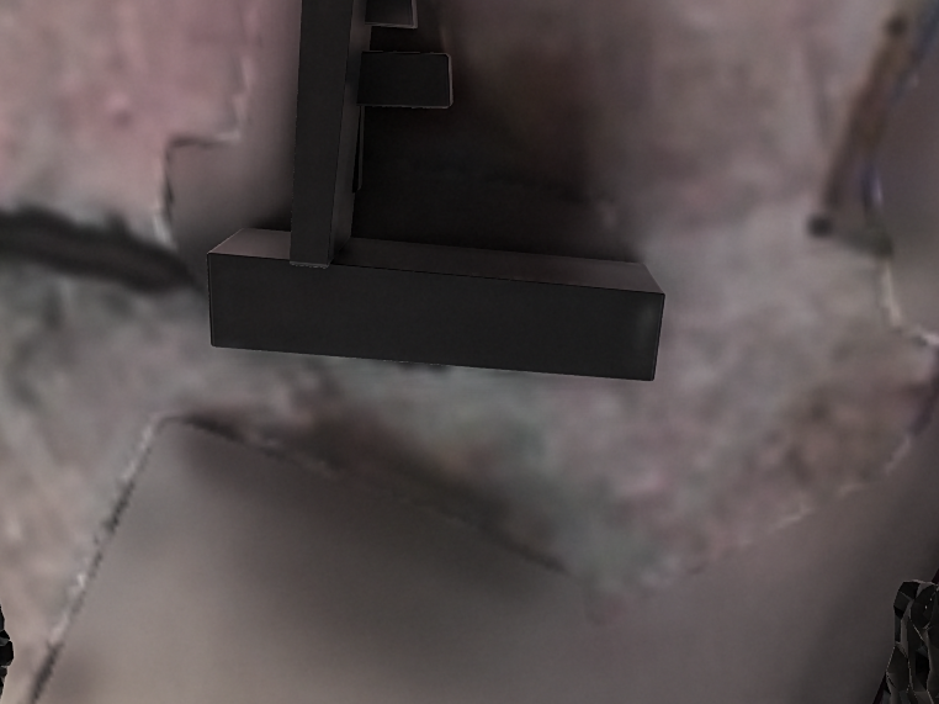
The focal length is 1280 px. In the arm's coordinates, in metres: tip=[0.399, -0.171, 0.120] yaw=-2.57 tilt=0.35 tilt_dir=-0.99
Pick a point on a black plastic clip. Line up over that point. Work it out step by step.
Black plastic clip: at (488, 319)
Where the gripper would land: (460, 431)
Error right in the image ≈ 0.003 m
Error up in the image ≈ 0.017 m
Image right, in the arm's axes = (cos(yaw), sin(yaw)) = (cos(-2.57), sin(-2.57)) = (-0.841, -0.541)
Image up, in the arm's axes = (-sin(yaw), cos(yaw)) = (0.541, -0.841)
Move = error right × image right + error up × image up = 0.003 × (-0.841, -0.541) + 0.017 × (0.541, -0.841) = (0.007, -0.016) m
Target = tip + move = (0.399, -0.171) + (0.007, -0.016) = (0.406, -0.187) m
Distance to move = √(0.007² + (-0.016)²) = 0.017 m
Already lined up (within 0.02 m)? 0.017 < 0.02, so yes
